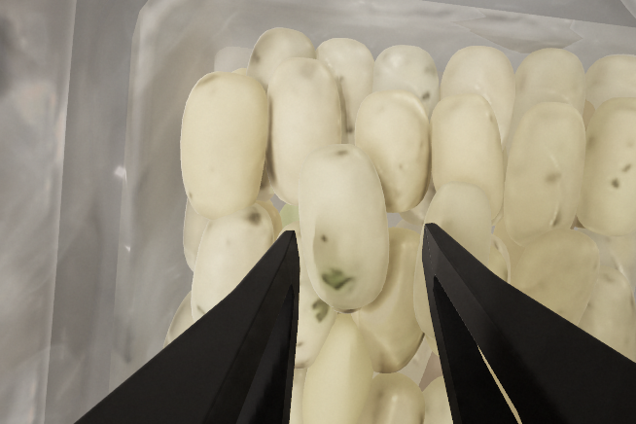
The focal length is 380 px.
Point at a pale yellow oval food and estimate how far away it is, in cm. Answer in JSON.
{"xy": [630, 192], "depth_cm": 15.2}
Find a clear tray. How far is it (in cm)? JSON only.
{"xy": [510, 27], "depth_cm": 17.0}
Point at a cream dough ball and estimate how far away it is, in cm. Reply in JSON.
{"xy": [329, 183], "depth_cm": 12.2}
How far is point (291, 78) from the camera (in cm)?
14.8
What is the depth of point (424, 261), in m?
0.11
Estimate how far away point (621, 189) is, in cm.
15.2
